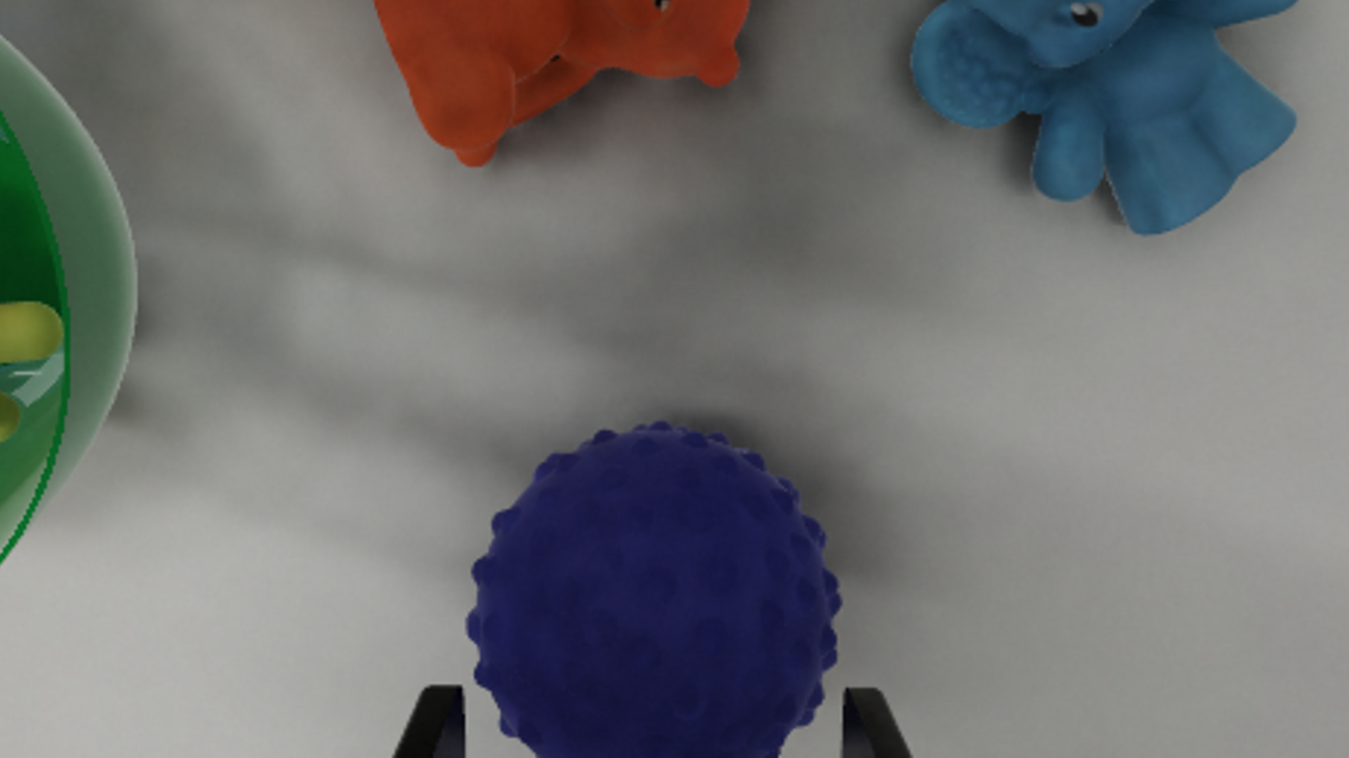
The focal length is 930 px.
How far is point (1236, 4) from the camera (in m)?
0.210
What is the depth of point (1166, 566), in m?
0.267
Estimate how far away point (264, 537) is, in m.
0.259
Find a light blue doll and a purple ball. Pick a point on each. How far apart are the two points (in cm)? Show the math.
Light blue doll: pixel (1107, 42), depth ≈ 20.9 cm
Purple ball: pixel (654, 642), depth ≈ 17.8 cm
Gap in the image plane ≈ 16.2 cm
Depth gap = 20.9 − 17.8 = 3.1 cm
Total distance = √(gap in the image plane² + depth gap²) = √(16.2² + 3.1²) = 16.5 cm
